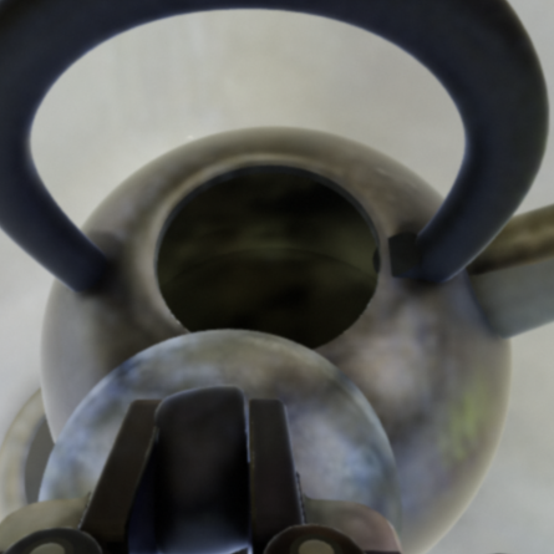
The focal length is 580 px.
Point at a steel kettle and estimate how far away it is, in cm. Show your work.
Location: (420, 255)
Endpoints: (43, 314), (547, 138)
Size in pixels = √((547 - 43)² + (314 - 138)²) = 534 px
Actual size ≈ 15.6 cm
Distance = focal length × actual size / size in pixels = 580 × 15.6 / 534 = 16.9 cm
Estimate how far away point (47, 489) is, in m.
0.122
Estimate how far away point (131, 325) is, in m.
0.172
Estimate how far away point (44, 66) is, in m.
0.111
